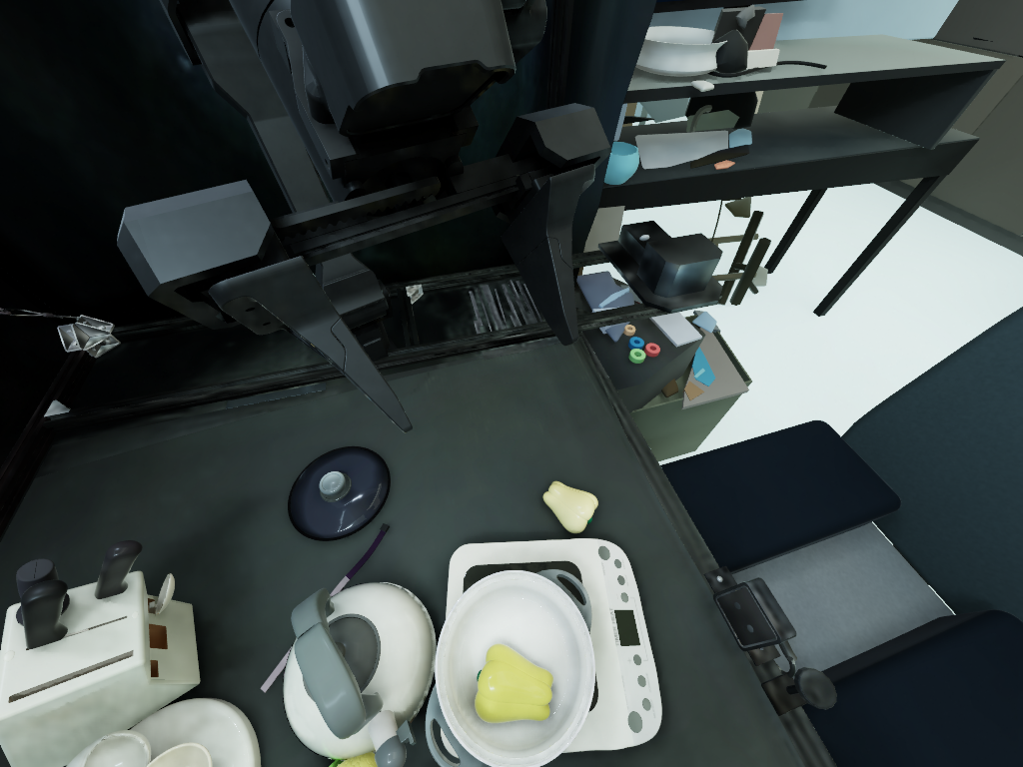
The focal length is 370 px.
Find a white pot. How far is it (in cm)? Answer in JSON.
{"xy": [546, 642], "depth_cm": 32.0}
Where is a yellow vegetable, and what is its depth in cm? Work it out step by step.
Pixel: (526, 697)
Edge pixels: (477, 681), (551, 688)
Size in pixels = sqrt((551 - 477)^2 + (688 - 681)^2) = 74 px
Physical size: about 5.8 cm
Depth = focal length * physical size / size in pixels = 370 * 5.8 / 74 = 29.0 cm
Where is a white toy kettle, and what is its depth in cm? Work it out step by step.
Pixel: (388, 707)
Edge pixels: (286, 662), (431, 680)
Size in pixels = sqrt((431 - 286)^2 + (680 - 662)^2) = 146 px
Physical size: about 11.7 cm
Depth = focal length * physical size / size in pixels = 370 * 11.7 / 146 = 29.7 cm
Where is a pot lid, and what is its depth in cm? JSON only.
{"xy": [337, 480], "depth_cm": 42.1}
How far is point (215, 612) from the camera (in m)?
0.364
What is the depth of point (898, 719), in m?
0.417
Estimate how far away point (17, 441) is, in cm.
45.9
